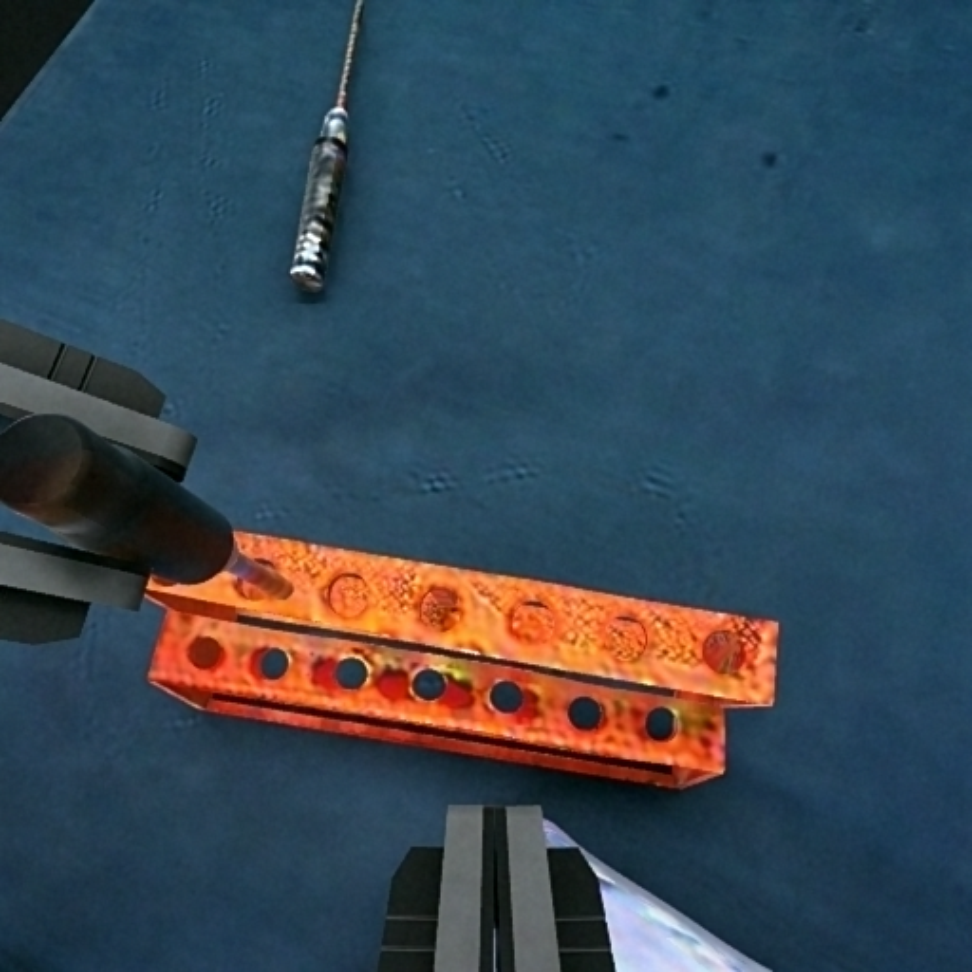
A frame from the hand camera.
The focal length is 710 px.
Q1. Checking alignment with the orange rack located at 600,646: does the arm go left or right?
A1. right

Q2. From the hand camera, give pixel 183,437's vertical offset from the gripper centerline.
A2. up by 5.8 centimetres

Q3. Is pixel 183,437 sitting left or right of the fingertips?
A3. left

Q4. How much reach is still needed along the approach axis to get level with the orange rack?
A4. 8.8 centimetres

Q5. Exercise: find the lateral displacement from the fingertips to pixel 589,819.
A5. right by 3.6 centimetres

Q6. Pixel 359,750 sits on which side of the fingers, left or right?
A6. left

